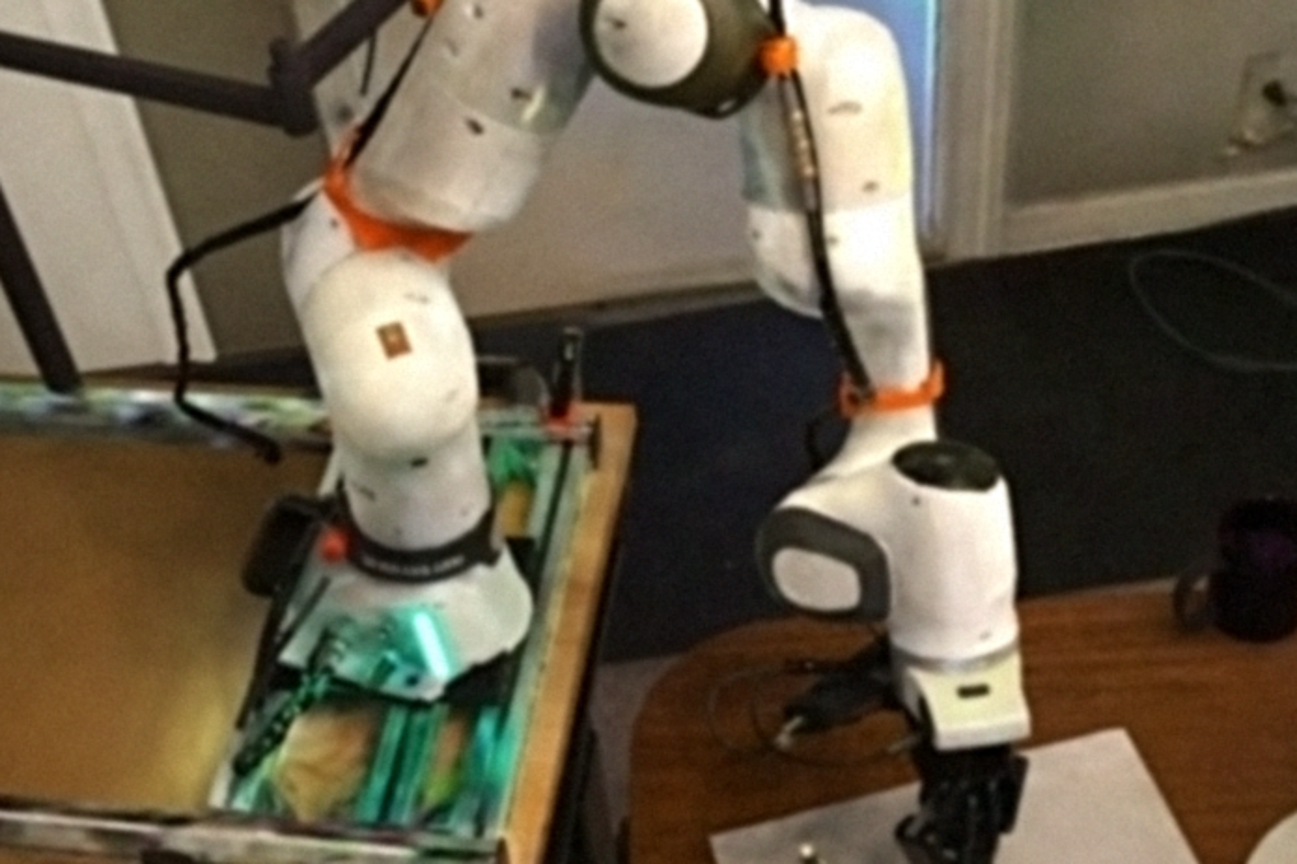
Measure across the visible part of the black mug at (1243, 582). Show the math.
True size ≈ 12.2 cm
Edge pixels: (1230, 638), (1265, 494)
Apparent size = sqrt((1265 - 1230)^2 + (638 - 494)^2) = 148 px
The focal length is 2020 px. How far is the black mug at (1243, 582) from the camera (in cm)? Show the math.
Depth = focal length * true size / apparent size = 2020 * 12.2 / 148 = 166.5 cm
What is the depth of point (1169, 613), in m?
1.714
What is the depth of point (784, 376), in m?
3.112
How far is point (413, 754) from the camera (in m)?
1.630
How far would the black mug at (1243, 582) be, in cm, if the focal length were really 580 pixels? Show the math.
Depth = focal length * true size / apparent size = 580 * 12.2 / 148 = 47.8 cm
